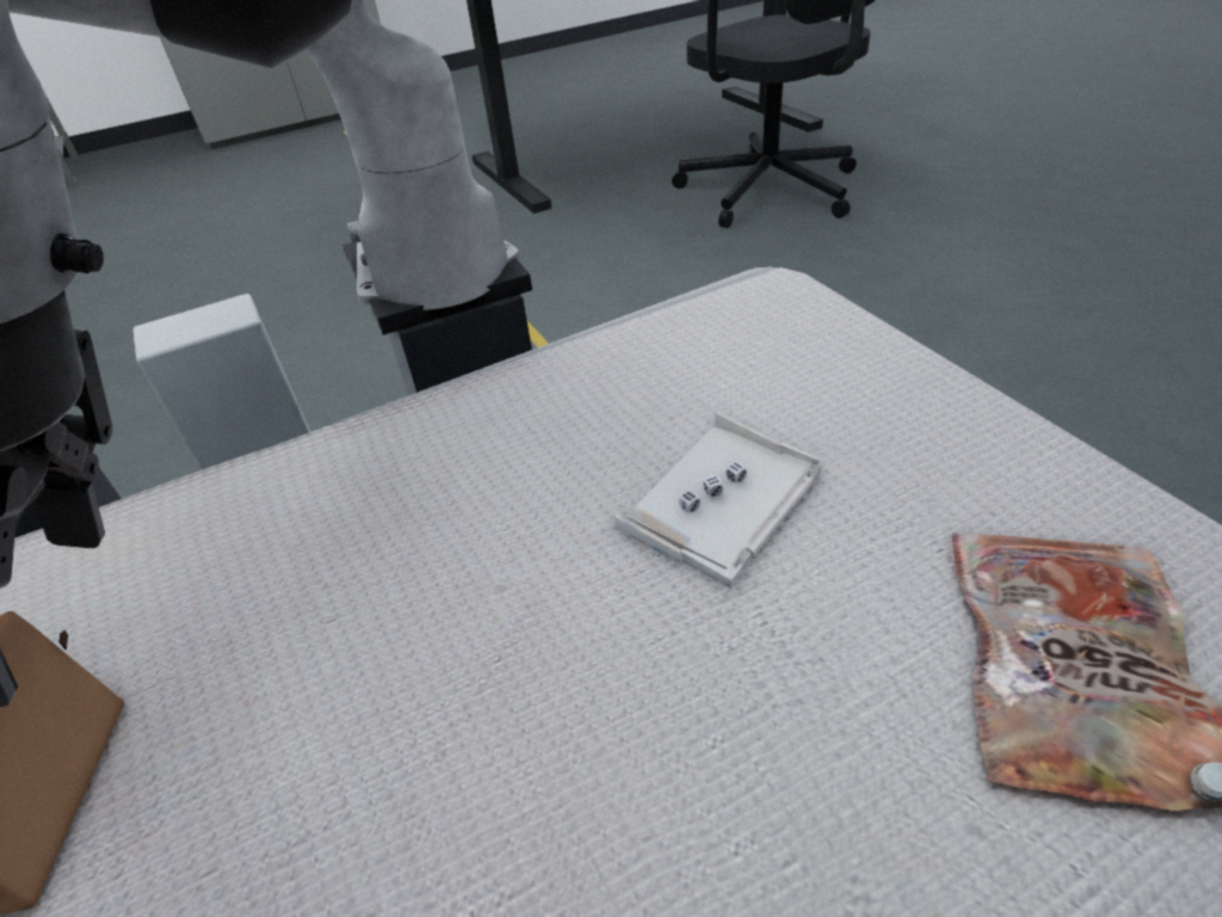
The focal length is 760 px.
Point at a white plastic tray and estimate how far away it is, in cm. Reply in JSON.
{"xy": [745, 528], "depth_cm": 54.6}
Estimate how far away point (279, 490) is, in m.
0.63
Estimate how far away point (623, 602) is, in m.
0.51
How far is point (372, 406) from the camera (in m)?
1.86
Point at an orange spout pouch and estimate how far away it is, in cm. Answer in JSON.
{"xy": [1087, 684], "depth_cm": 42.6}
